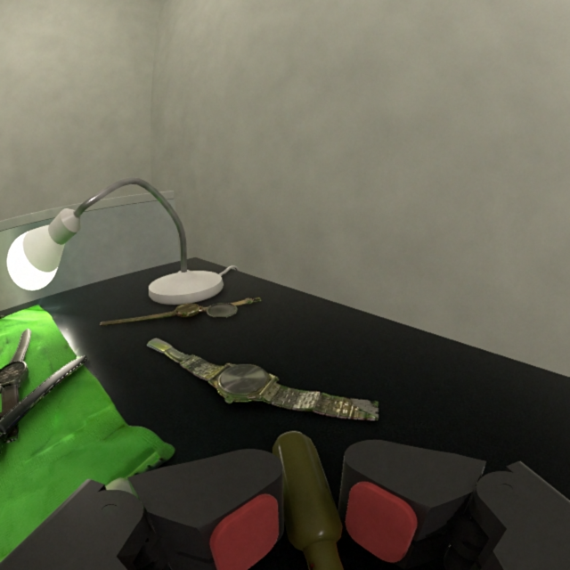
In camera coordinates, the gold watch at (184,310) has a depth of 33.4 cm.
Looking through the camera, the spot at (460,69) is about 45.7 cm away.
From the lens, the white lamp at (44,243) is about 27.3 cm away.
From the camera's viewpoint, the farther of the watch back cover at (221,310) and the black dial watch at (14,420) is the watch back cover.
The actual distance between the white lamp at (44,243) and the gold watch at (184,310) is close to 22.0 cm.
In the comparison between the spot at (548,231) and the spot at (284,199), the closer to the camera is the spot at (548,231).
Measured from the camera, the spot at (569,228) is 39.2 cm away.
